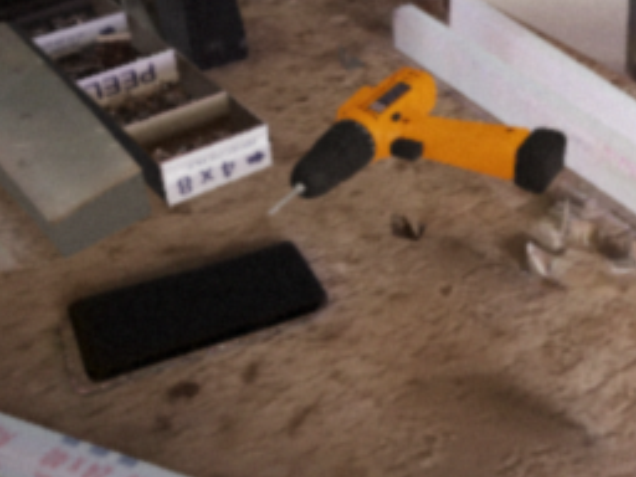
**I'd like to know the distance between the yellow cordless drill @ (x=490, y=150) and the black phone @ (x=277, y=281). Answer in m.**
0.213 m

**I'd like to know the distance between the long grey-green slab @ (x=31, y=135) and the point at (x=398, y=36). Answer in m.**
0.378 m

**I'd like to know the distance between the point at (x=453, y=83) and the point at (x=341, y=142). Answer in m.**
0.194 m

